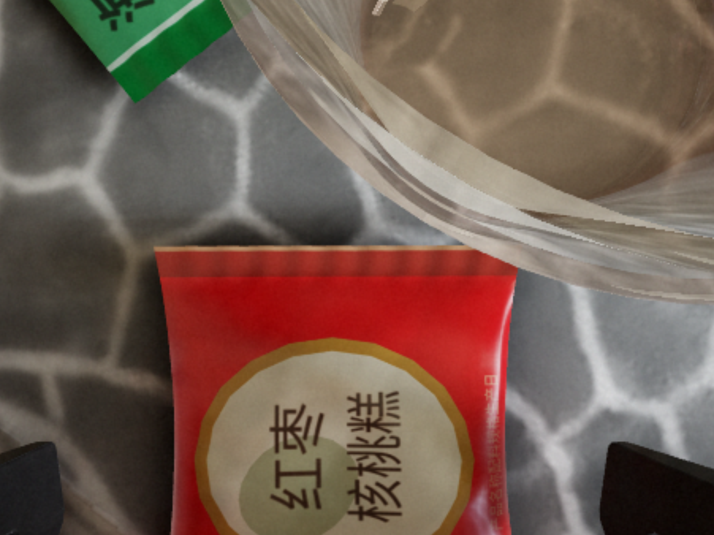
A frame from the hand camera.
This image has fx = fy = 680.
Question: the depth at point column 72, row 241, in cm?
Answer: 12.7 cm

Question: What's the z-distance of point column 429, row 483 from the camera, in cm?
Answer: 10.8 cm

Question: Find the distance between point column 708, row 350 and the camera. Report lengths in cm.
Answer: 12.9 cm

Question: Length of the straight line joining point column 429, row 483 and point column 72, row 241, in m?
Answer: 0.078 m

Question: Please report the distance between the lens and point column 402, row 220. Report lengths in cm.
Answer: 13.0 cm

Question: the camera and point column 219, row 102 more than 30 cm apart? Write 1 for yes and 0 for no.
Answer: 0

